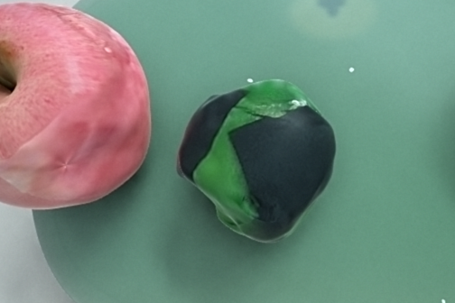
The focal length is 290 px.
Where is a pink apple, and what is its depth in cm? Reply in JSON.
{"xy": [48, 67], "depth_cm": 8.5}
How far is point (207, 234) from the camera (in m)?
0.13
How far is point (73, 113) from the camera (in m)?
0.08
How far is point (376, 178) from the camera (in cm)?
12.7
